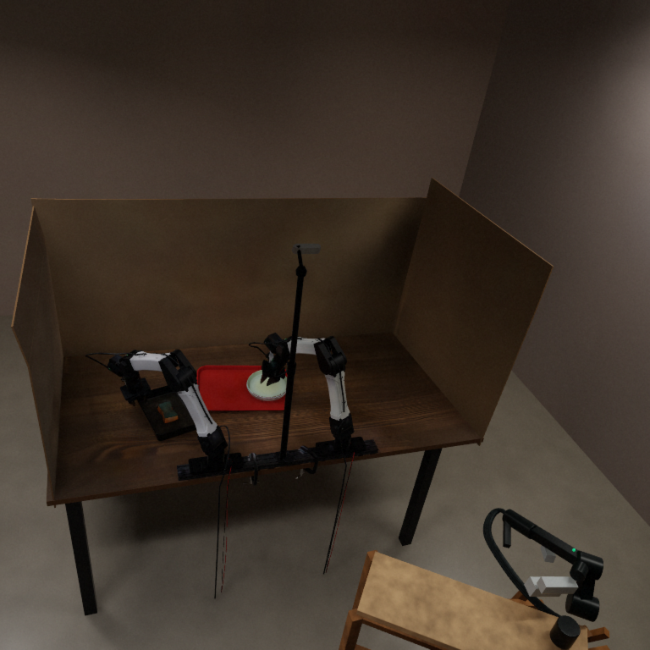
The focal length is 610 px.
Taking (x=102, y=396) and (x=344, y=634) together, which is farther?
(x=102, y=396)

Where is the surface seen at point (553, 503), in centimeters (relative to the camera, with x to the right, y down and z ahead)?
(126.2, 98.2, 337.5)

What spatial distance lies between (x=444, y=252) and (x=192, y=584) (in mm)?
1857

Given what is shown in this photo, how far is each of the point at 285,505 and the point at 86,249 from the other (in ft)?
5.22

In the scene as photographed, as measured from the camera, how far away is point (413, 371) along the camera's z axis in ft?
9.76

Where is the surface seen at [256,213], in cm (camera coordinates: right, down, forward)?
(-29.5, -47.6, 261.9)

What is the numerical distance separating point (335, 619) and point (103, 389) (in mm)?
1412

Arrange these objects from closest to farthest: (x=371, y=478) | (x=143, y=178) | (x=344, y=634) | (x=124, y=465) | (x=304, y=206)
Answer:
(x=344, y=634) → (x=124, y=465) → (x=304, y=206) → (x=371, y=478) → (x=143, y=178)

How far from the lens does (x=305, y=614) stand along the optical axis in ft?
8.76

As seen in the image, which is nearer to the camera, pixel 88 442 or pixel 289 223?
pixel 88 442

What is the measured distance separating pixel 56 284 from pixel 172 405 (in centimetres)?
69.5

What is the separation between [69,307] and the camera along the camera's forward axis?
8.587 ft

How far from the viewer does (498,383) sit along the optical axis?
250.7 cm

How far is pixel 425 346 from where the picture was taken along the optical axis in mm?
2961

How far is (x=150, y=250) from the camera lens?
257.3cm

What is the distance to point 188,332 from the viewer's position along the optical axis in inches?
112.54

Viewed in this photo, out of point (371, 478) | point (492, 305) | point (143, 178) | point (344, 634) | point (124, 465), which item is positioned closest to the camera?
point (344, 634)

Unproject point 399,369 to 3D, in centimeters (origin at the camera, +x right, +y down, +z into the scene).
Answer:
(36.0, 21.6, 297.6)

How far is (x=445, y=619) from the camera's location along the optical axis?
1837mm

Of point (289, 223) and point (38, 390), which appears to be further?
point (289, 223)

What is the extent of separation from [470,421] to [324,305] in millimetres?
886

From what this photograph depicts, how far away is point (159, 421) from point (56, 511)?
0.92m

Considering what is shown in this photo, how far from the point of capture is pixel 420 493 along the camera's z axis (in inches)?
110.46
